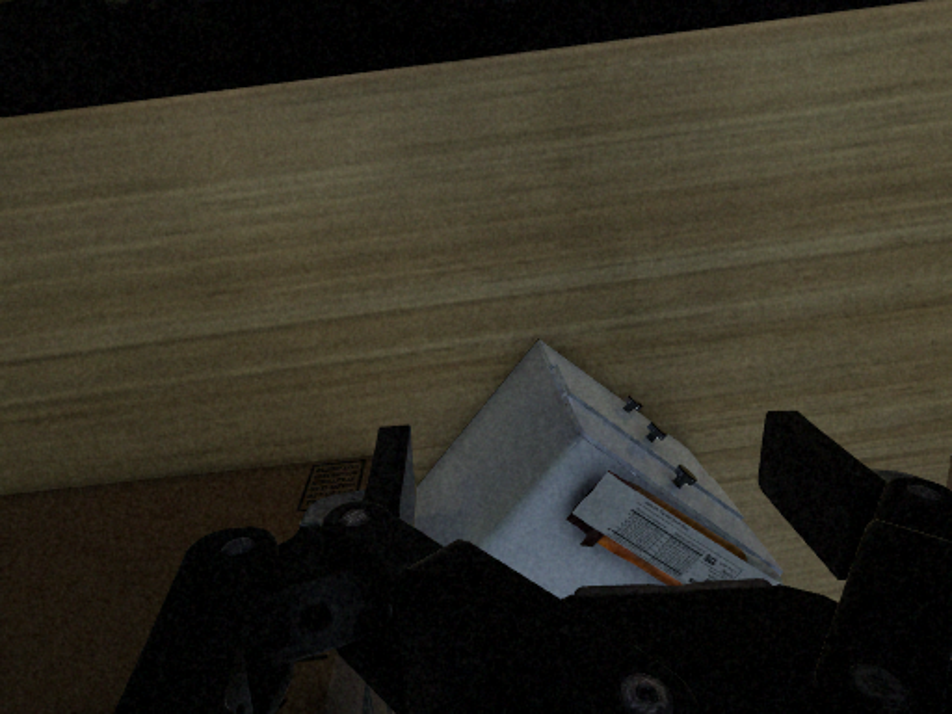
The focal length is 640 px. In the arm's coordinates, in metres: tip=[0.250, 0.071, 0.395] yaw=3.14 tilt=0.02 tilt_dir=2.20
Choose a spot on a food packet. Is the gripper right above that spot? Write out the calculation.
Food packet: pixel (640, 523)
Where the gripper would land: (487, 237)
Gap right in the image ≈ 0.066 m
Gap up in the image ≈ -0.125 m
Image right, in the arm's axes = (cos(yaw), sin(yaw)) = (cos(3.14), sin(3.14)) = (-1.000, 0.002)
Image up, in the arm's axes = (-sin(yaw), cos(yaw)) = (-0.002, -1.000)
Move = gap right × image right + gap up × image up = 0.066 × (-1.000, 0.002) + (-0.125) × (-0.002, -1.000) = (-0.066, 0.125) m
New position = tip + move = (0.250, 0.071) + (-0.066, 0.125) = (0.184, 0.196) m
Distance to move = √((-0.066)² + 0.125²) = 0.141 m
Lined up (within 0.02 m)? 0.141 ≥ 0.02, so no
